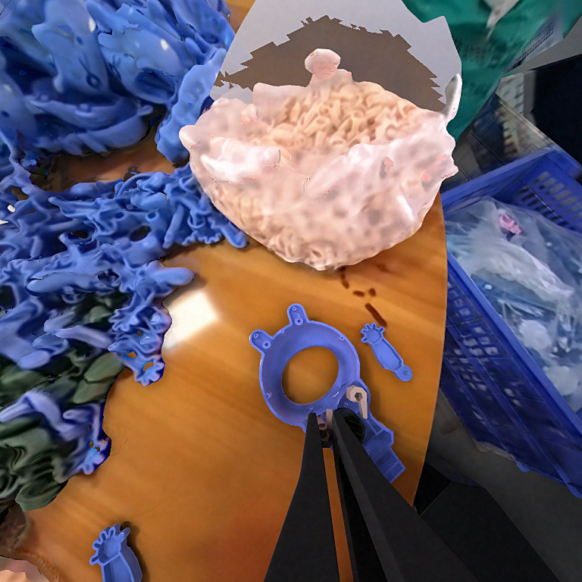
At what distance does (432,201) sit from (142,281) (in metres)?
0.224

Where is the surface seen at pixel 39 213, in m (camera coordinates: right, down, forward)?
(-0.208, -0.064, 0.165)

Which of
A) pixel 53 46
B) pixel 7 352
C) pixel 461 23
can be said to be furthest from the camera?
pixel 461 23

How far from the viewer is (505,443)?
1.995 ft

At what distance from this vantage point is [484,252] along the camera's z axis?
63.0 cm

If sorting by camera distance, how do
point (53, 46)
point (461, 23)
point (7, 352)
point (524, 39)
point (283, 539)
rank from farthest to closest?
point (524, 39) → point (461, 23) → point (53, 46) → point (7, 352) → point (283, 539)

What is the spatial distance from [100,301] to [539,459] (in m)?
0.998

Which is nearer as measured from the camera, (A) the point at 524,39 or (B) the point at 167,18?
(B) the point at 167,18

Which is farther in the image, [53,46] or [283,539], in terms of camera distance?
[53,46]

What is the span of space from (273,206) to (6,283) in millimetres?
186

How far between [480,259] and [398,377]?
74.5cm

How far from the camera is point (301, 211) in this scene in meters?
0.131

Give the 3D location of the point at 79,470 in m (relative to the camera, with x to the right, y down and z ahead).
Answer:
(-0.128, 0.109, 0.121)

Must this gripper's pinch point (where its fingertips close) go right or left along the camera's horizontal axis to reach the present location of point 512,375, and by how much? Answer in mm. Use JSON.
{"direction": "right", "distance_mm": 557}

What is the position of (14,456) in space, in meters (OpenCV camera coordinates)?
(-0.155, 0.093, 0.112)

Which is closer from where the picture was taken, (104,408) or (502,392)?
(104,408)

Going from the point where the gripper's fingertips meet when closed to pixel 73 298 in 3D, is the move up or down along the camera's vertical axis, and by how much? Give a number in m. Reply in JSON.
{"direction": "up", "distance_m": 0.058}

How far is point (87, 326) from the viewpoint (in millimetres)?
138

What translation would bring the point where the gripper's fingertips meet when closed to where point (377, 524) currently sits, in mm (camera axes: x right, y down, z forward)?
(6, -6, -48)

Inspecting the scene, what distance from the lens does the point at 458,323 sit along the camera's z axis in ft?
1.972

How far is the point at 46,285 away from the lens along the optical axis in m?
0.132

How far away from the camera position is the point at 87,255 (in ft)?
0.489

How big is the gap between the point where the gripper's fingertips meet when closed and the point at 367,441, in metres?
0.035

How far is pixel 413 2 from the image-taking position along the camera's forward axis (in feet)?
1.354

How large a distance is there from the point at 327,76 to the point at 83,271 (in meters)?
0.247

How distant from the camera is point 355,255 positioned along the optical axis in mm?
147

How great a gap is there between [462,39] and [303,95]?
55.4 cm
